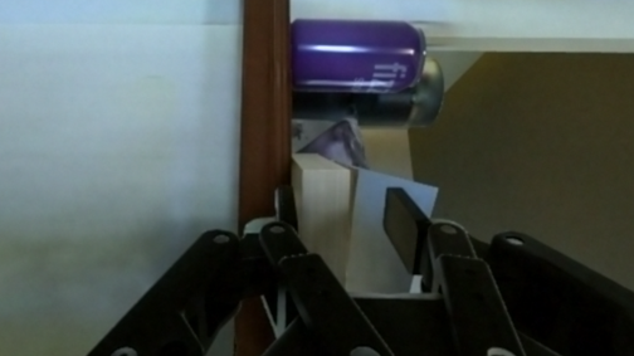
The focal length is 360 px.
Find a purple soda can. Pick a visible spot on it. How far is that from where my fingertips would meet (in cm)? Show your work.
Where the fingertips would meet: at (338, 204), depth: about 16.9 cm
Purple soda can: at (332, 69), depth: about 31.6 cm
Forward = object depth - fingertip depth = 31.6 - 16.9 = 14.7 cm
Right of the fingertips: about 2.4 cm
Down from the fingertips: about -9.6 cm
Straight-line distance = sqrt(forward^2 + right^2 + down^2) = sqrt(14.7^2 + 2.4^2 + (-9.6)^2) = 17.7 cm
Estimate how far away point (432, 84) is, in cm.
41.5
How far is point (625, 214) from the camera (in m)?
1.39
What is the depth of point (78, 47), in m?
0.37
